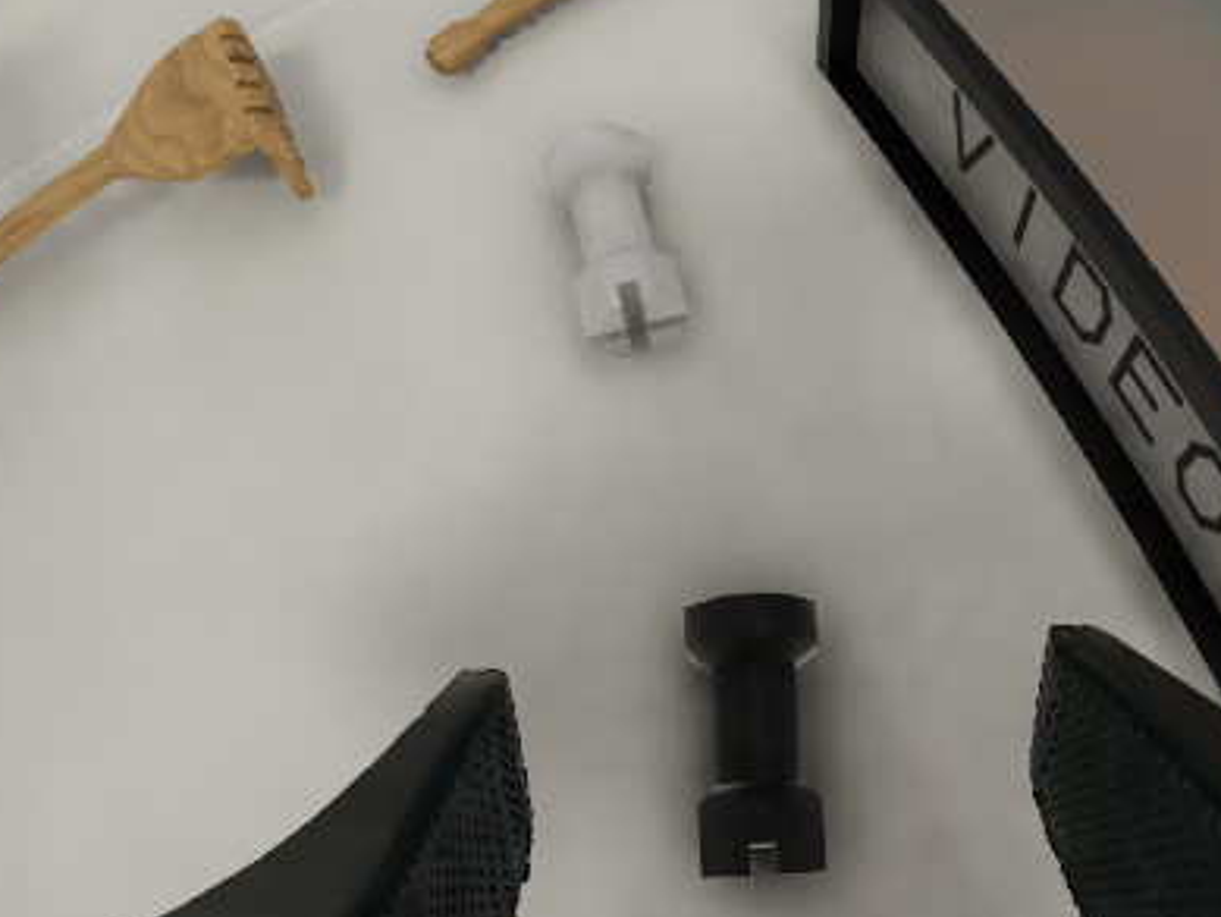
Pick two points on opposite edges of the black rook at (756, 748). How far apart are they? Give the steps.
Physical span ≈ 4.0 cm
Opposite edges: (749, 593), (762, 847)
Span in the image = √((762 − 749)² + (847 − 593)²) = 254 px
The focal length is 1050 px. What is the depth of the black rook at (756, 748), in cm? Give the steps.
Distance from the camera = focal length × physical span ÷ span in the image = 1050 × 4.0 ÷ 254 = 16.5 cm
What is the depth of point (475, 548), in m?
0.20
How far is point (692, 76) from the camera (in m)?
0.24
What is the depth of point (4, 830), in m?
0.18
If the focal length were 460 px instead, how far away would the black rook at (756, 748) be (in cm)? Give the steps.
Distance from the camera = focal length × physical span ÷ span in the image = 460 × 4.0 ÷ 254 = 7.2 cm
